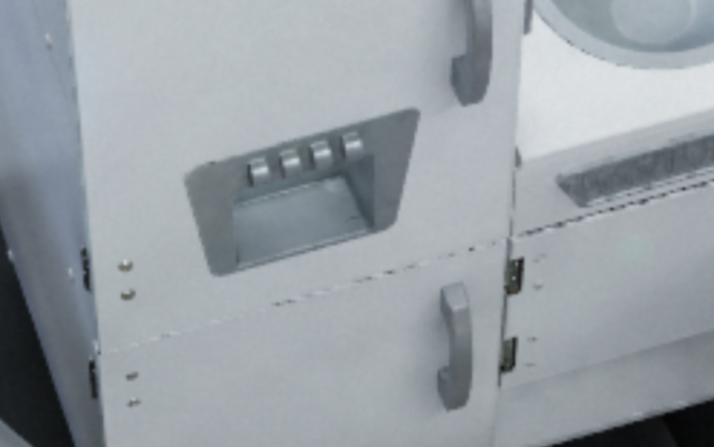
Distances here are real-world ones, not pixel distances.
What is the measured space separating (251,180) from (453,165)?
13.8 cm

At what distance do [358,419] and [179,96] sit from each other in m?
0.426

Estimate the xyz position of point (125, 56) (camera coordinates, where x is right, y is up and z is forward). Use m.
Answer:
(-0.122, 0.088, 2.369)

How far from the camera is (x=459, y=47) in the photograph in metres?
2.470

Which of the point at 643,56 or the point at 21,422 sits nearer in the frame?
the point at 643,56

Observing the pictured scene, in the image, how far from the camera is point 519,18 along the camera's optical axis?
2.466 meters

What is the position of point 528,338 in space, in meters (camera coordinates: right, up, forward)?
(0.105, -0.071, 2.773)

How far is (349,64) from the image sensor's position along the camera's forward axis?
244.8cm

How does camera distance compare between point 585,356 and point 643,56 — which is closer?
point 643,56

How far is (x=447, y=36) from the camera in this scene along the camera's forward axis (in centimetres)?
245.6

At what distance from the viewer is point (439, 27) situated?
2.446 meters

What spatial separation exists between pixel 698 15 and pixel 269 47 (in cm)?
39.4

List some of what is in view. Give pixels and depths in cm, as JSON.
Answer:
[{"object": "door", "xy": [646, 269], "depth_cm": 274.8}]

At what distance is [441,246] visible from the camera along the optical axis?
264.6cm

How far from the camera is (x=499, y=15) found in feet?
8.060

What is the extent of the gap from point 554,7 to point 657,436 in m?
0.463

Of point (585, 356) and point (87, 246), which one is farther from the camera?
point (585, 356)

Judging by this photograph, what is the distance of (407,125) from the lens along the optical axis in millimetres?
2519
